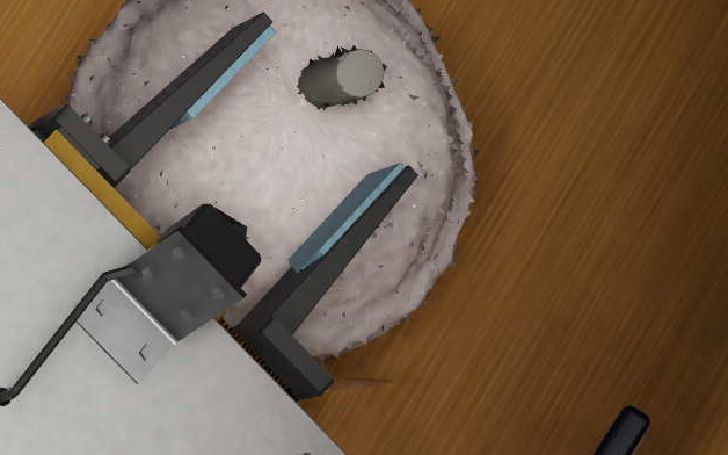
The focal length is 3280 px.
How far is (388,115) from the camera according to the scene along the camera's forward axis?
1037 millimetres

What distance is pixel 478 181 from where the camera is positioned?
1.209 metres

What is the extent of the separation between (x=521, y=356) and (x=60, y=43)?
207 mm

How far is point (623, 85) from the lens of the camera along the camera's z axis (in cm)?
122.1

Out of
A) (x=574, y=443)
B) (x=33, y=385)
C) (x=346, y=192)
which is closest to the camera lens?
(x=33, y=385)

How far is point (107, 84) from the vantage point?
1068 mm

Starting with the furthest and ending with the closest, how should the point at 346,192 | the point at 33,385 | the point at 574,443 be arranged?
1. the point at 574,443
2. the point at 346,192
3. the point at 33,385

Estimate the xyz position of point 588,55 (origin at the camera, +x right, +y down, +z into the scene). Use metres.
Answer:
(0.084, -0.064, 1.224)

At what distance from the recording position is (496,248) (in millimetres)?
1202

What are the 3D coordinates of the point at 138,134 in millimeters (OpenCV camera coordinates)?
(-66, -27, 962)

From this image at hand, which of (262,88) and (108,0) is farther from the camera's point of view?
(108,0)

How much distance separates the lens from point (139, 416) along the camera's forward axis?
945 millimetres

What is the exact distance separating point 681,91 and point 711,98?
0.038 feet

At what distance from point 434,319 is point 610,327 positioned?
0.211 feet

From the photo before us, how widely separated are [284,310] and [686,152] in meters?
0.286

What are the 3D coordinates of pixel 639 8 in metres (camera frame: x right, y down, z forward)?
(0.103, -0.082, 1.229)

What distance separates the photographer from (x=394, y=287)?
1.060 meters

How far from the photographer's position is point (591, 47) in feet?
4.017

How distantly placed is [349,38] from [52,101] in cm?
20.5

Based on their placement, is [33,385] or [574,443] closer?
[33,385]

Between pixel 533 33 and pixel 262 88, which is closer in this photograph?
pixel 262 88

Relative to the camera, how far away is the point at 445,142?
1.053 meters

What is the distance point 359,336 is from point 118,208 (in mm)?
141
